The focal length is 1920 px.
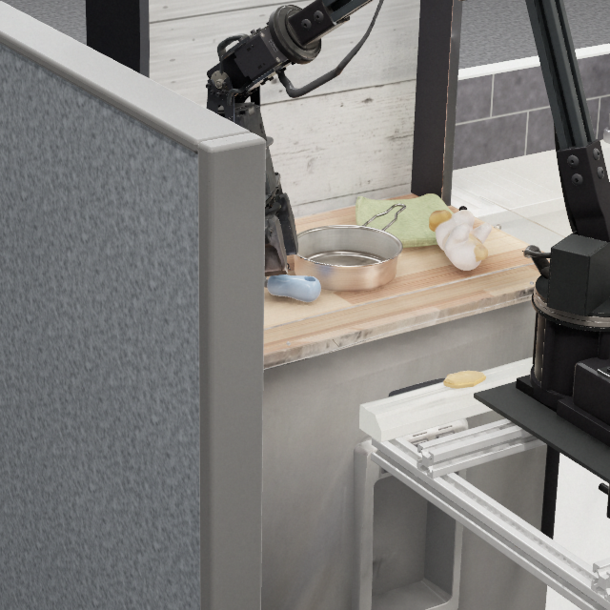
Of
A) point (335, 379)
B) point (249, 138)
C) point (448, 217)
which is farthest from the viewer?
point (448, 217)

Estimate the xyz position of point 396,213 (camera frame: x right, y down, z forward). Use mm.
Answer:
(83, -82, 1731)

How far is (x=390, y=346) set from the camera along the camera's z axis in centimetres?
160.8

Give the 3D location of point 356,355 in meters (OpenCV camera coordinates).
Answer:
(0.043, 0.042, 1.592)

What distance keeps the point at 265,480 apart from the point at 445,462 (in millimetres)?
238

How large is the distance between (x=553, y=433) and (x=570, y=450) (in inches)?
1.10

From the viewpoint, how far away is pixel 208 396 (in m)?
1.32

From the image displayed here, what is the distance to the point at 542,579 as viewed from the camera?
1294 mm

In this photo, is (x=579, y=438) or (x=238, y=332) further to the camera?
(x=579, y=438)

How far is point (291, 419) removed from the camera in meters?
1.58

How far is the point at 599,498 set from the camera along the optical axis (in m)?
1.89

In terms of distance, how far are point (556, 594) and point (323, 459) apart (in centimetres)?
40.0

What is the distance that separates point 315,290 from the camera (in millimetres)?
1602

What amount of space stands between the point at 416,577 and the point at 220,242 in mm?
588

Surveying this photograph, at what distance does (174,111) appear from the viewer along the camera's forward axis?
4.321ft

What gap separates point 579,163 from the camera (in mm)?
1387

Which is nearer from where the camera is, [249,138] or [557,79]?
[249,138]
